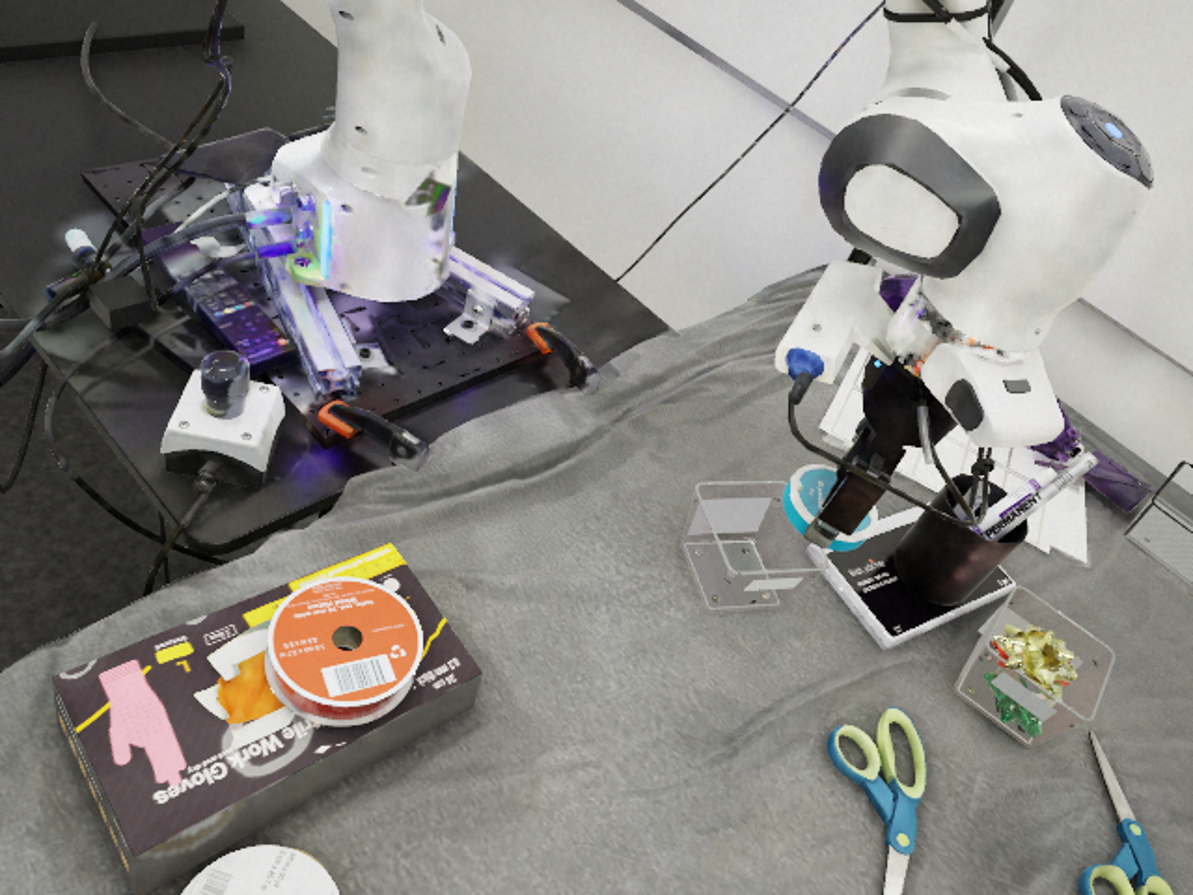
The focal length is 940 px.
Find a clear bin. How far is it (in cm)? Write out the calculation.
Position in the image: (750, 552)
Edges: (749, 481), (758, 609)
Span in pixels = sqrt((758 - 749)**2 + (609 - 481)**2) = 128 px
Actual span ~ 11.5 cm
Depth = focal length * actual span / span in pixels = 940 * 11.5 / 128 = 84.5 cm
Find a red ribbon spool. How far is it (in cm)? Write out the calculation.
Position in the image: (315, 692)
Edges: (264, 652), (420, 652)
Span in pixels = 420 - 264 = 156 px
Actual span ~ 9.9 cm
Depth = focal length * actual span / span in pixels = 940 * 9.9 / 156 = 59.7 cm
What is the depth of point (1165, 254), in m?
1.10
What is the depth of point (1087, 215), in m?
0.52
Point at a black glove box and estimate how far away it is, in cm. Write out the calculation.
Position in the image: (209, 731)
Edges: (228, 606), (313, 795)
Span in pixels = sqrt((313 - 228)**2 + (795 - 606)**2) = 207 px
Actual span ~ 14.0 cm
Depth = focal length * actual span / span in pixels = 940 * 14.0 / 207 = 63.6 cm
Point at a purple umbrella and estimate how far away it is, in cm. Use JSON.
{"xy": [1106, 480], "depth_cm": 109.8}
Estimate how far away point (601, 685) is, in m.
0.75
